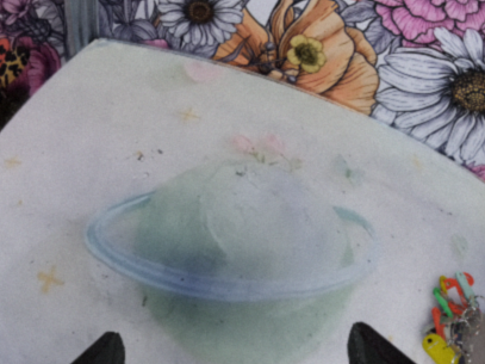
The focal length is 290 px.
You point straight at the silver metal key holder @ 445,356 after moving 203 mm to the right and 134 mm down.
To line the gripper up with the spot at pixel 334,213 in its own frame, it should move 103 mm to the right and 44 mm down.
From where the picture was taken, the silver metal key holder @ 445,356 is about 207 mm away.
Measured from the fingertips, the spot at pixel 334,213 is 215 mm away.
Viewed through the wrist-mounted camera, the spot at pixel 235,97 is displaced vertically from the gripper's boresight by 57 mm up.
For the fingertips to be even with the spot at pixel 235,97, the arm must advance 303 mm.
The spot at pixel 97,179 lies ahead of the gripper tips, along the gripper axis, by 168 mm.
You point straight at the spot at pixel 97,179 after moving 122 mm to the left and 2 mm up.
